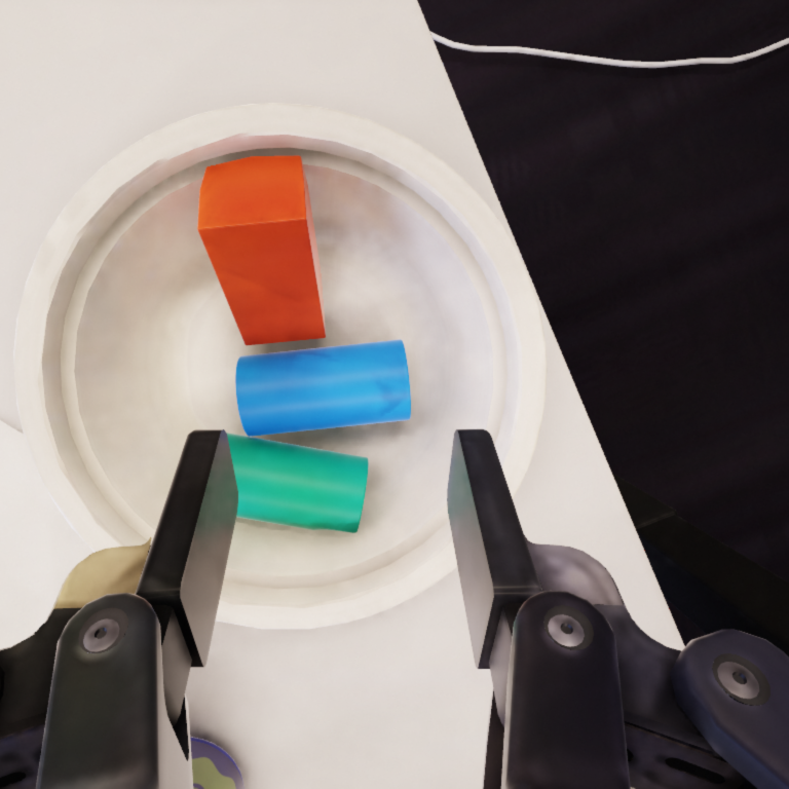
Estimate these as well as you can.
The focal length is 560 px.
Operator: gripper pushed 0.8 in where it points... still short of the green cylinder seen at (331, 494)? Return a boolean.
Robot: True
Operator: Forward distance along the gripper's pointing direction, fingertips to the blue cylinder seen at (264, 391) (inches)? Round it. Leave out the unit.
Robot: 3
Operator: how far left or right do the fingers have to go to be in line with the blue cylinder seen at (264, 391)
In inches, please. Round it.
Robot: left: 1
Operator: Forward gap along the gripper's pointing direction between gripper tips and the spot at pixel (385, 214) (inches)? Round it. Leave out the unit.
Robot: 4
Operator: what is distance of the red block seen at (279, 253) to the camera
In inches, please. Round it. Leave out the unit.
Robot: 6
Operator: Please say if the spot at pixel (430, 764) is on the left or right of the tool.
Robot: right
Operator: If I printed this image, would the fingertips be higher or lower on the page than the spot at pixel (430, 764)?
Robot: Higher
